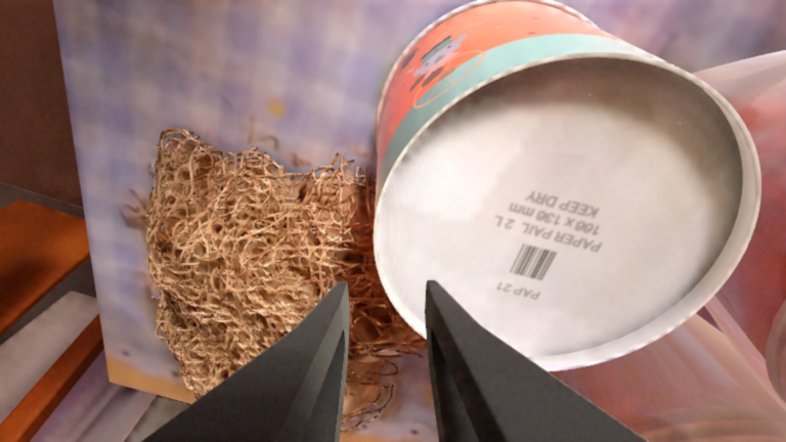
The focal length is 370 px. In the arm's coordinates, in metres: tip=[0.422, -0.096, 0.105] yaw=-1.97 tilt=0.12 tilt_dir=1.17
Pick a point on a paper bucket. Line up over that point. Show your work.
Paper bucket: at (612, 228)
Spot straight below the gripper: (397, 234)
Error right in the picture ≈ 0.080 m
Error up in the picture ≈ 0.007 m
Picture right, in the arm's axes = (cos(yaw), sin(yaw)) = (cos(-1.97), sin(-1.97)) = (-0.389, -0.921)
Picture up, in the arm's axes = (-sin(yaw), cos(yaw)) = (0.921, -0.389)
Move = error right × picture right + error up × picture up = 0.080 × (-0.389, -0.921) + 0.007 × (0.921, -0.389) = (-0.025, -0.076) m
Goal = tip + move = (0.422, -0.096) + (-0.025, -0.076) = (0.397, -0.172) m
Distance to move = √((-0.025)² + (-0.076)²) = 0.080 m
Lined up before moving (within 0.02 m)? 0.080 ≥ 0.02, so no
